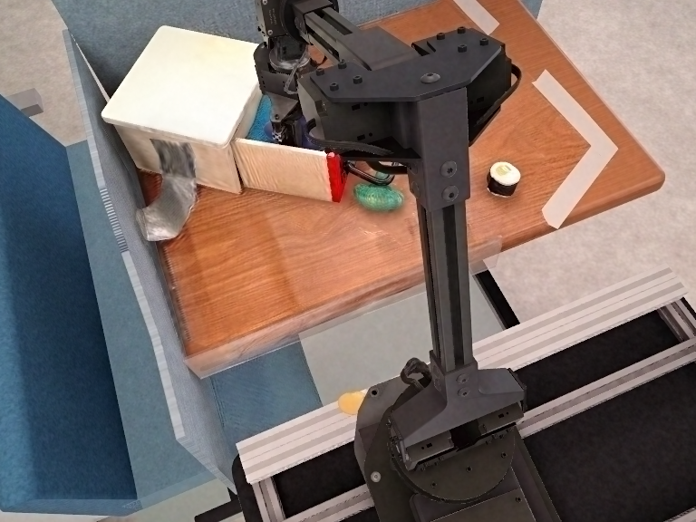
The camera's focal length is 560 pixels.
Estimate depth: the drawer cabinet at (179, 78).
~24.9 in
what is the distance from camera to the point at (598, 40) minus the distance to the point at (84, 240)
~31.2 in
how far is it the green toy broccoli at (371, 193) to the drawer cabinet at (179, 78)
~9.9 in
